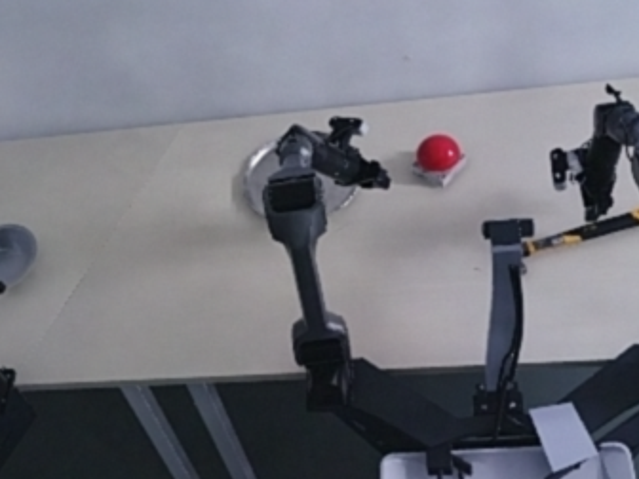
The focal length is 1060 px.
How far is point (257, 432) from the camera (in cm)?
285.4
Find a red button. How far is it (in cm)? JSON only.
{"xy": [445, 156], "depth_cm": 216.1}
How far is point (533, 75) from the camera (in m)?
2.268
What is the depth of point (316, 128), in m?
2.363
